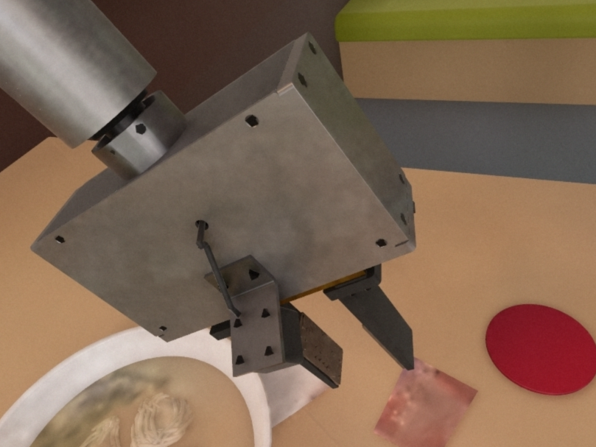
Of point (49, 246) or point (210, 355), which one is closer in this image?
point (49, 246)

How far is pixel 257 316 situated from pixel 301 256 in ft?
0.111

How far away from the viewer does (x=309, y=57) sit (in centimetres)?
15.7

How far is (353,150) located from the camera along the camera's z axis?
0.160 metres

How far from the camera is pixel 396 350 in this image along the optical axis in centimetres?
24.0

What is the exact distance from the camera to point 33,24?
0.469ft

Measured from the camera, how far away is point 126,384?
0.371m

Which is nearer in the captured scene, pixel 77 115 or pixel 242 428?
pixel 77 115

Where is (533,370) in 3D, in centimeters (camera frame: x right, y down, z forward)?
(20.5, 12.8, 38.7)

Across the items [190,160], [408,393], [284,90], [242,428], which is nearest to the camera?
[284,90]

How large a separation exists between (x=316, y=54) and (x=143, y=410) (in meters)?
0.295

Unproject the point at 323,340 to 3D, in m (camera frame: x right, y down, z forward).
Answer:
(0.016, 0.071, 0.276)

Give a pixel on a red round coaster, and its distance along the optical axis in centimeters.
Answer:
[542, 347], 40.1 centimeters

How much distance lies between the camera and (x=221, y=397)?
34.6cm

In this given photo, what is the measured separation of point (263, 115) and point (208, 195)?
1.66 inches

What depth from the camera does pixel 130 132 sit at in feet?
0.545

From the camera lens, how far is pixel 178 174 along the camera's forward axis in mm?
167

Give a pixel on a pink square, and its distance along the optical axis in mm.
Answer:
[426,420], 376 mm

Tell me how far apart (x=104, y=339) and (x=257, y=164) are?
28.3cm
